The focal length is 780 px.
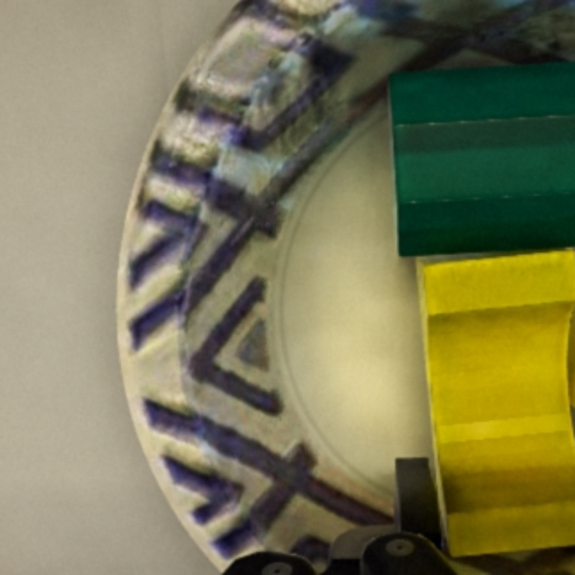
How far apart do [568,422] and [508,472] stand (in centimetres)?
1.7

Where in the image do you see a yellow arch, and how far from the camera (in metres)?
(529, 449), 0.157 metres

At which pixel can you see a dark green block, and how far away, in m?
(458, 145), 0.139 m

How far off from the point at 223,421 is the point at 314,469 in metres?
0.030

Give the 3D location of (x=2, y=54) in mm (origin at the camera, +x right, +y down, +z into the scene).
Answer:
(-62, -51, 184)

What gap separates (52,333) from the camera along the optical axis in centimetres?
18.9

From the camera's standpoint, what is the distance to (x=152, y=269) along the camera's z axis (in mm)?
143

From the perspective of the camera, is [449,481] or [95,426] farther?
[95,426]

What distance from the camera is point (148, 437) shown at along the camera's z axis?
149mm

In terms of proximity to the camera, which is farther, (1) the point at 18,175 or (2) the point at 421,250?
(1) the point at 18,175

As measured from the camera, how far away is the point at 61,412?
19.1 cm

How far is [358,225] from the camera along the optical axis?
17.6 centimetres

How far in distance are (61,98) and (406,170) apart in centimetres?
8.6

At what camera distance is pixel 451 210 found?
5.54 inches

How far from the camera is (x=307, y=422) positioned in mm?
177

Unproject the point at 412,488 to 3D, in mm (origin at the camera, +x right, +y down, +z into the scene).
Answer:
(23, 37, 141)

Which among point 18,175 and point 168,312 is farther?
point 18,175

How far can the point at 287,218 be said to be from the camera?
17.2 cm

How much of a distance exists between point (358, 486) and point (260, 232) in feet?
0.204
